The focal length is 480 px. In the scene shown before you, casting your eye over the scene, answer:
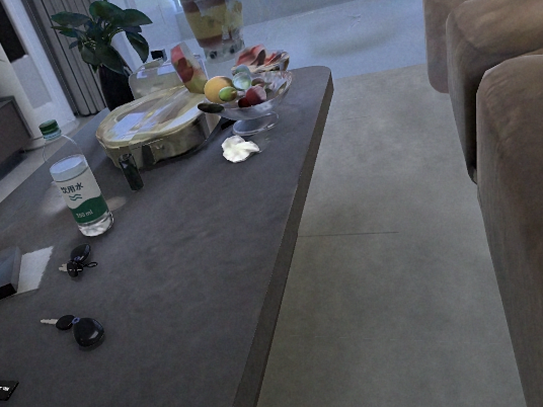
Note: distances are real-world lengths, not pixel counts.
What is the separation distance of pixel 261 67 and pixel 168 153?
1.283 feet

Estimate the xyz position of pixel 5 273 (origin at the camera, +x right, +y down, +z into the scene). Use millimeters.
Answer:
(-468, 124, 790)

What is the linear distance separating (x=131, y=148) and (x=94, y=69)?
0.596 m

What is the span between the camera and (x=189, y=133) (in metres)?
1.058

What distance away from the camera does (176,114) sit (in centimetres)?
109.6

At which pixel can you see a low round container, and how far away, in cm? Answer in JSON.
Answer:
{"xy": [199, 135], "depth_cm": 108.1}

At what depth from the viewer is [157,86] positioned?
131.2 centimetres

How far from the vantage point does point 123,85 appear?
1383mm

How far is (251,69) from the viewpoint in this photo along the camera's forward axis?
129.6 cm

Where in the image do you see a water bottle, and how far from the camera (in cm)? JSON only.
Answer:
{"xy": [63, 151], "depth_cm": 78.1}

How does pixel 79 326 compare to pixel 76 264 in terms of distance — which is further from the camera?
pixel 76 264

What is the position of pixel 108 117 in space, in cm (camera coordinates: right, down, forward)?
(-42.7, -22.4, 121.0)

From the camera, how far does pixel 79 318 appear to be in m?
0.667

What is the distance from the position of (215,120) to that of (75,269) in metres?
0.536

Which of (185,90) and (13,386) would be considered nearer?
(13,386)

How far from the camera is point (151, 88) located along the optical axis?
1.319m

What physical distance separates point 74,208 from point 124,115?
1.389 ft

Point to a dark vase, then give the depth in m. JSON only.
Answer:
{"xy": [113, 70], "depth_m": 1.318}

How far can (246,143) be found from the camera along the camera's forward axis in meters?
1.005

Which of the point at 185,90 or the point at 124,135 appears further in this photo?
the point at 185,90
